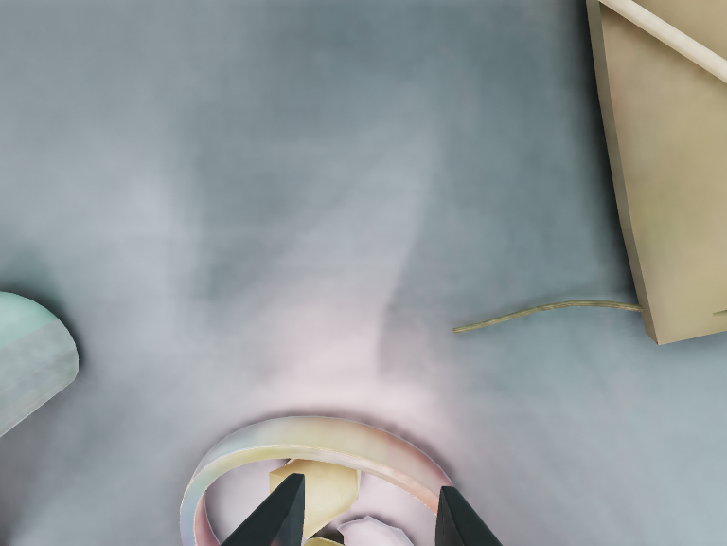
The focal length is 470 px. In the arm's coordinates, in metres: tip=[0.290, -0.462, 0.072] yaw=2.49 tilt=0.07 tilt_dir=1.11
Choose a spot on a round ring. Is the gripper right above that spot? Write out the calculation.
Round ring: at (343, 449)
Where the gripper would land: (373, 401)
Offset right in the picture: about -0.007 m
Offset up in the picture: about -0.005 m
Picture right, in the arm's axes = (cos(yaw), sin(yaw)) = (cos(2.49), sin(2.49)) = (-0.795, 0.606)
Picture up, in the arm's axes = (-sin(yaw), cos(yaw)) = (-0.606, -0.795)
Move = offset right * picture right + offset up * picture up = -0.007 * (-0.795, 0.606) + (-0.005) * (-0.606, -0.795) = (0.009, 0.000) m
Target = tip + move = (0.290, -0.462) + (0.009, 0.000) = (0.299, -0.462) m
Distance to move = sqrt(0.009^2 + 0.000^2) = 0.009 m
Lined up (within 0.02 m)? 0.009 < 0.02, so yes
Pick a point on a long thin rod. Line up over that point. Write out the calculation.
Long thin rod: at (671, 40)
Where the gripper would land: (373, 401)
Offset right in the picture: about 0.049 m
Offset up in the picture: about 0.093 m
Picture right, in the arm's axes = (cos(yaw), sin(yaw)) = (cos(2.49), sin(2.49)) = (-0.795, 0.606)
Picture up, in the arm's axes = (-sin(yaw), cos(yaw)) = (-0.606, -0.795)
Move = offset right * picture right + offset up * picture up = 0.049 * (-0.795, 0.606) + 0.093 * (-0.606, -0.795) = (-0.095, -0.044) m
Target = tip + move = (0.290, -0.462) + (-0.095, -0.044) = (0.195, -0.506) m
Distance to move = sqrt((-0.095)^2 + (-0.044)^2) = 0.105 m
Already lined up (within 0.02 m)? 0.105 >= 0.02, so no
